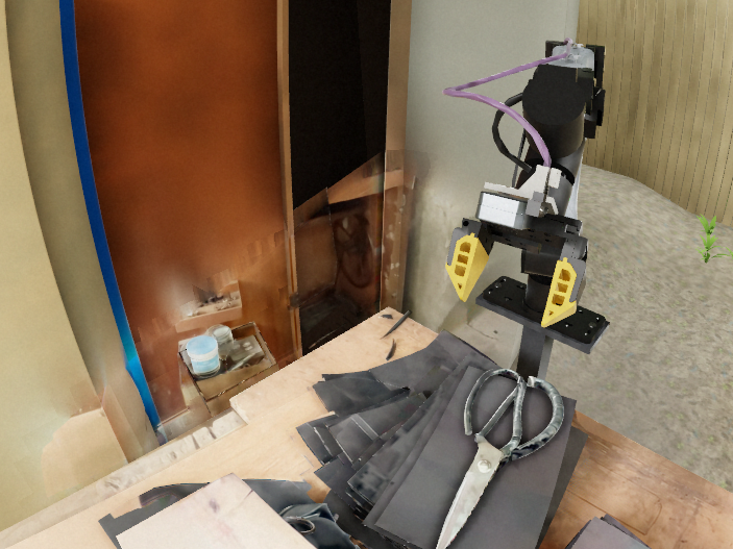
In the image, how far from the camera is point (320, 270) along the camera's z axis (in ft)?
6.161

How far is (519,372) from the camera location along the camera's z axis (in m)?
0.816

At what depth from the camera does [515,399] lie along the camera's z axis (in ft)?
1.588

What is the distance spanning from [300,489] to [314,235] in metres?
1.333

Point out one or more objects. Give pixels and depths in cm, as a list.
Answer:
- steel scissors (458,517): 37.8 cm

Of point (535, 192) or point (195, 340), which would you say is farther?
point (195, 340)

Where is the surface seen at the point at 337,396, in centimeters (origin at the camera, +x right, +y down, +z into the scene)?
(-3.9, 16.1, 63.2)

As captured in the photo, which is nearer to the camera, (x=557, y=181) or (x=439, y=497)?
(x=557, y=181)

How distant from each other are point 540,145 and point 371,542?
399 millimetres

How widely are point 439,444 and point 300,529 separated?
0.509ft

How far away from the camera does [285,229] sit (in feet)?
4.799

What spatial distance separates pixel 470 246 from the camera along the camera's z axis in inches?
18.37

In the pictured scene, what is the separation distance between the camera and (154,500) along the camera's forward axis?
1.609 feet

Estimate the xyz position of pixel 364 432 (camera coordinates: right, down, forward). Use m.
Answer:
(-0.003, 0.177, 0.529)

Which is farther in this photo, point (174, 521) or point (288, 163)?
point (288, 163)

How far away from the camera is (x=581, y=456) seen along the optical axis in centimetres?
52.3

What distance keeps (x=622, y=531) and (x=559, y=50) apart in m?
0.606

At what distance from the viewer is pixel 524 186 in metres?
0.379
